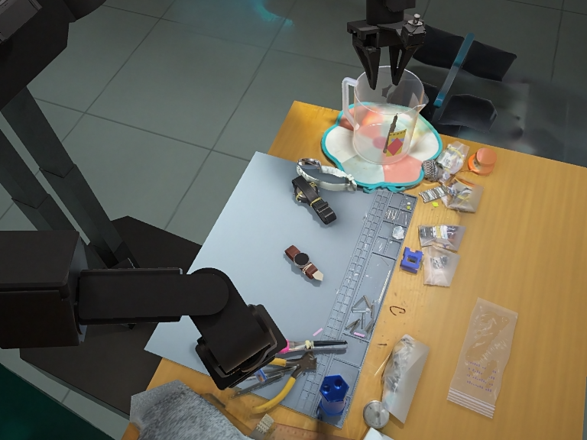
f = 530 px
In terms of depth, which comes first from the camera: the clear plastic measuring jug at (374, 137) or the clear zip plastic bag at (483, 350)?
clear zip plastic bag
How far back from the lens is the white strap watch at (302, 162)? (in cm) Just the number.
98.4
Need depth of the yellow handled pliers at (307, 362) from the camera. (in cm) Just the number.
80.4
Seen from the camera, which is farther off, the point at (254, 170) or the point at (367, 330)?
point at (254, 170)
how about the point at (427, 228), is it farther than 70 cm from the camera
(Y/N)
Y.
